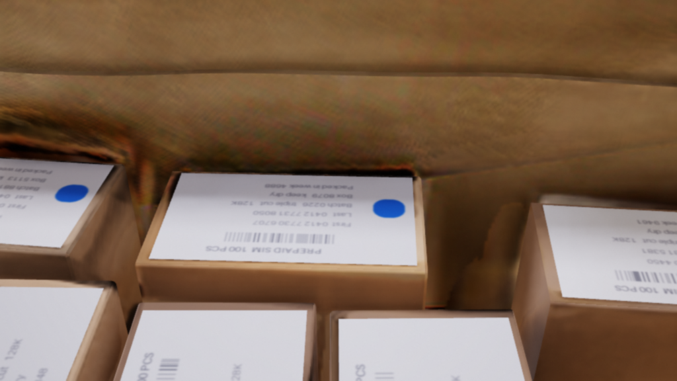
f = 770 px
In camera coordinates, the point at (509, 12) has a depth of 9 in.
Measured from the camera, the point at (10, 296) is 8 in away.
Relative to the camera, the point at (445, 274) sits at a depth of 11 in.
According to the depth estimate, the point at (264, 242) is 9 in from the camera.
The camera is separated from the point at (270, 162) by 10 in.
